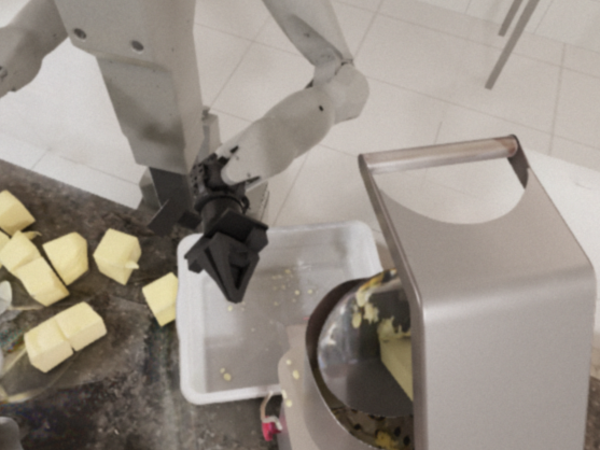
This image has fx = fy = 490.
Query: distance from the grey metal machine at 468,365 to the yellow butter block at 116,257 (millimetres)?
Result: That's roughly 899 millimetres.
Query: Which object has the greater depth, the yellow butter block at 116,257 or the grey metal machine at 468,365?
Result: I'd go with the yellow butter block.
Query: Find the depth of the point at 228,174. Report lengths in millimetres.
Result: Maybe 690 millimetres.
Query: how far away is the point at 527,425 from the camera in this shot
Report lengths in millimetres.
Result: About 325 millimetres from the camera.
